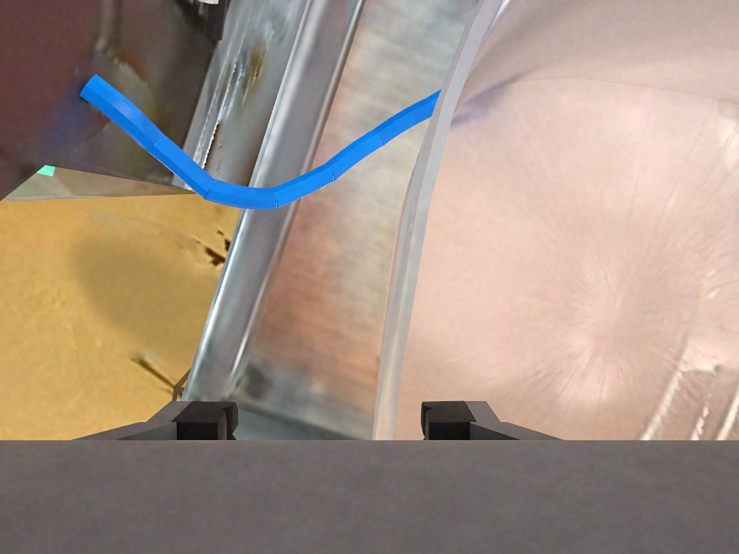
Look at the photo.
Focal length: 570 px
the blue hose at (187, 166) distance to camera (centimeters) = 26.9
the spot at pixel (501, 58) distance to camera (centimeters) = 24.3
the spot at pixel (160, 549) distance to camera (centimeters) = 5.2
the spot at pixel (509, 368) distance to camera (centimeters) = 32.7
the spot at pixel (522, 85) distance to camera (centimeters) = 31.0
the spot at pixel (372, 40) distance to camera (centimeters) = 38.3
